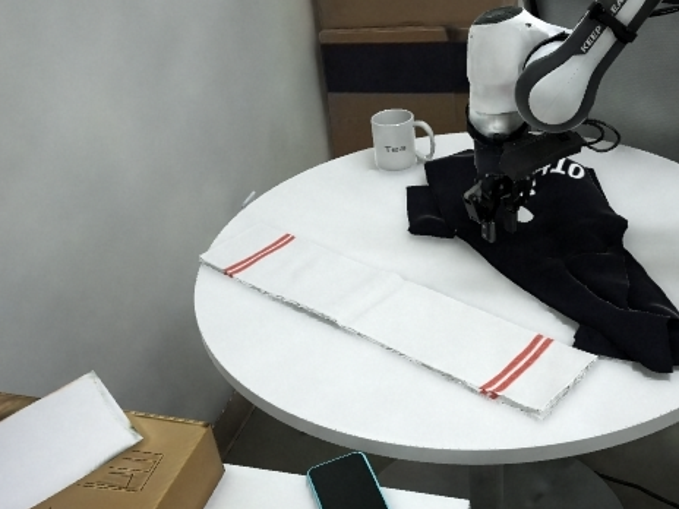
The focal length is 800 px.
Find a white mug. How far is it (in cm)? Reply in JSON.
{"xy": [403, 149], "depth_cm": 152.6}
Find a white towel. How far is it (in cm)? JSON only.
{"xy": [425, 341], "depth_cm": 109.2}
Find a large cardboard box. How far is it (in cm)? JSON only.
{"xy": [167, 474], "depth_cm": 82.8}
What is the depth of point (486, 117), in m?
1.131
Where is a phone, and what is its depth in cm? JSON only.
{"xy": [346, 490], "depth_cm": 87.9}
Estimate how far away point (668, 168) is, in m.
1.456
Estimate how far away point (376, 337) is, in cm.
110.8
